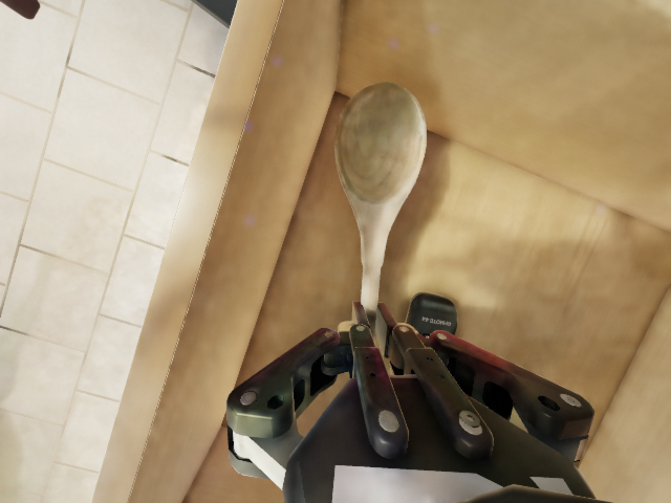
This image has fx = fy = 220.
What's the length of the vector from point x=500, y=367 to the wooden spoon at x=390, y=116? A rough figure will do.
~14 centimeters

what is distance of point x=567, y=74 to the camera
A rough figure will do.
~11 centimeters

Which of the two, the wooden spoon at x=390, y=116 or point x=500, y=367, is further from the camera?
The wooden spoon at x=390, y=116

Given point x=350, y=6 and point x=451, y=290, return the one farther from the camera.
Point x=451, y=290

